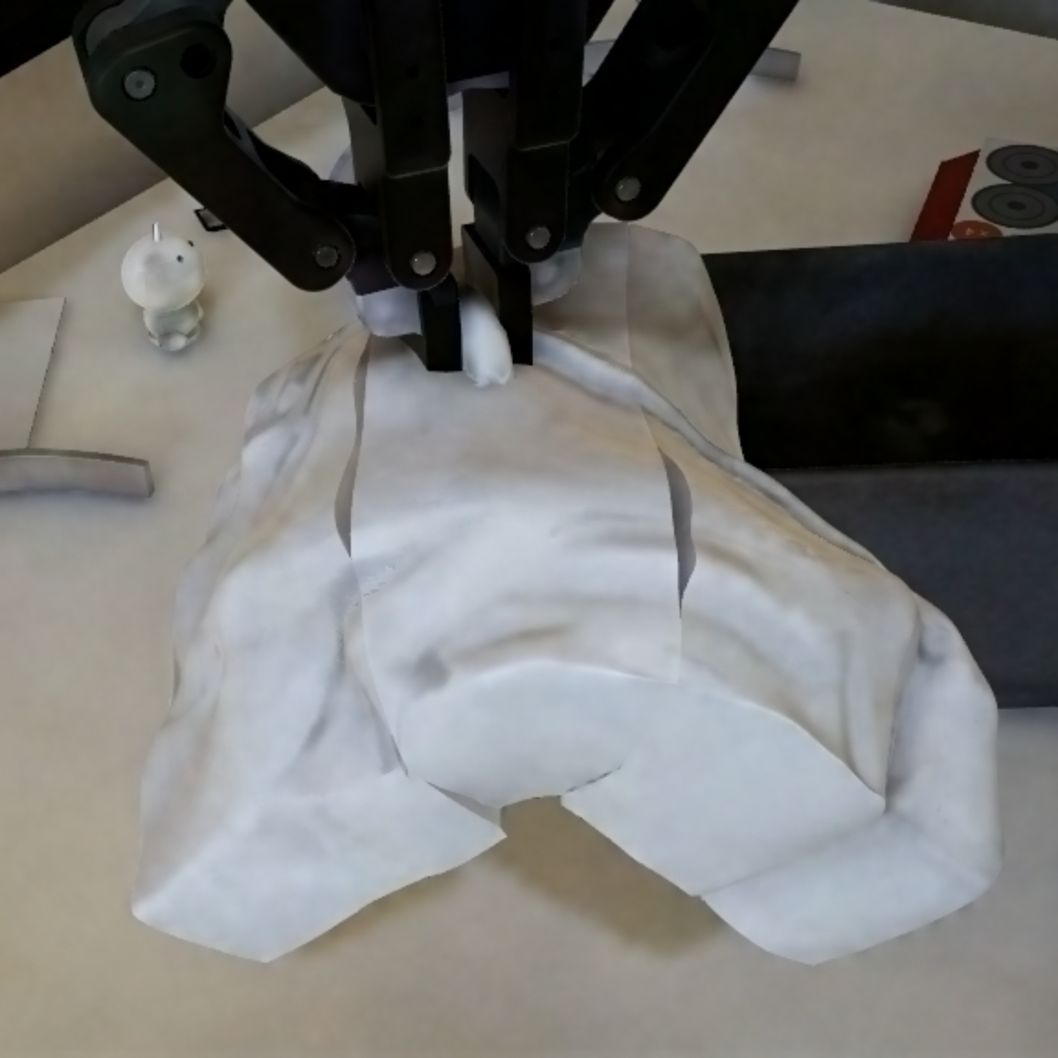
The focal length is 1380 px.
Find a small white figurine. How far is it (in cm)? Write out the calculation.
Position in the image: (175, 269)
Edge pixels: (146, 237), (196, 337)
Apparent span = √((196 - 146)² + (337 - 237)²) = 112 px
Real span ≈ 6.5 cm
Depth = focal length · real span / apparent span = 1380 · 6.5 / 112 = 80.1 cm
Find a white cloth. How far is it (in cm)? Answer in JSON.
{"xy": [467, 535], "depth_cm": 23.8}
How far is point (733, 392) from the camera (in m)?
0.330
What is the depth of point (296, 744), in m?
0.265
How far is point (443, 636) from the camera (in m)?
0.236
